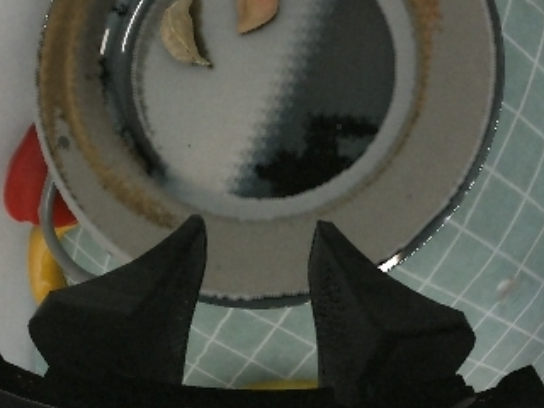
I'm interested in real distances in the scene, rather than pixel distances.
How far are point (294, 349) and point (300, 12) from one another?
260 millimetres

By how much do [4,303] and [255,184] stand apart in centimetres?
32.1

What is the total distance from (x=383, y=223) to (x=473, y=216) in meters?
0.091

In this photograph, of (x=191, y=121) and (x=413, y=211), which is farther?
(x=191, y=121)

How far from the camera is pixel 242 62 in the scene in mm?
197

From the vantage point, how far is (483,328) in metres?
0.221

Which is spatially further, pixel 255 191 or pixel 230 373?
pixel 230 373

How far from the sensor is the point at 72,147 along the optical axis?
0.178 m

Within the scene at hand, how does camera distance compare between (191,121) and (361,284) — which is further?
(191,121)

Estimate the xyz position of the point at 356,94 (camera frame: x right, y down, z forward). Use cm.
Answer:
(5.6, -7.0, 19.2)

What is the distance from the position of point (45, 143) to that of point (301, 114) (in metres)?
0.170

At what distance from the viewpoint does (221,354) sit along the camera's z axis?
26.2cm

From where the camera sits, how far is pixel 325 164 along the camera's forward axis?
0.206 metres

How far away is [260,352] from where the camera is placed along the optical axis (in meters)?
0.255

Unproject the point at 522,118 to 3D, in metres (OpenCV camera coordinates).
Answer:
(0.187, -0.056, 0.175)

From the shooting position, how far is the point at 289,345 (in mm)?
248

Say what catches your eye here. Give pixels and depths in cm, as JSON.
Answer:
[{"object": "beige dumpling", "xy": [182, 46], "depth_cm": 17.6}]

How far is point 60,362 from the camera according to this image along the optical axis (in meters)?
0.049
